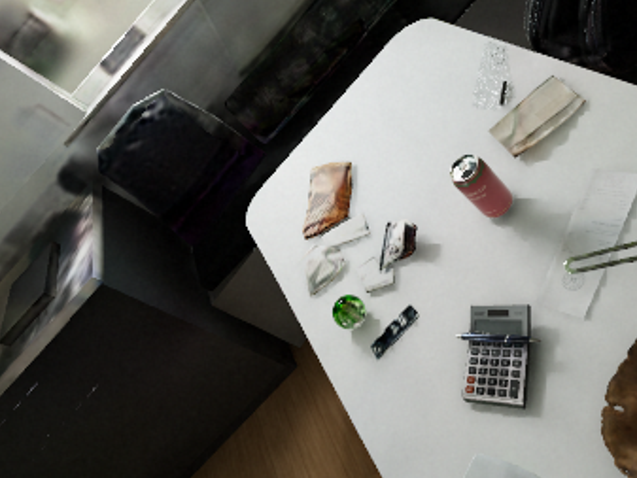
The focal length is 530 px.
Question: Please compute the straight-line distance between the spot at (x=583, y=80) and the spot at (x=439, y=63). (in metres)
Answer: 0.42

Question: Please give distance of the spot at (x=148, y=333) from the spot at (x=395, y=248). (in metres)
Answer: 1.10

Question: Depth to the spot at (x=275, y=348), please. (in metres)
Answer: 2.18

Question: Is it the spot at (x=439, y=63) or the spot at (x=395, y=248) that's closer to the camera?
Answer: spot at (x=395, y=248)

Question: Work out how far the spot at (x=275, y=348) is from the spot at (x=189, y=27). (in metres)
Answer: 1.26

Question: Has the spot at (x=189, y=27) got more than 1 m of space between it and the camera?
Answer: Yes

Question: Can you tell me which is farther away, the spot at (x=148, y=333) or the spot at (x=583, y=80)?
Answer: spot at (x=148, y=333)

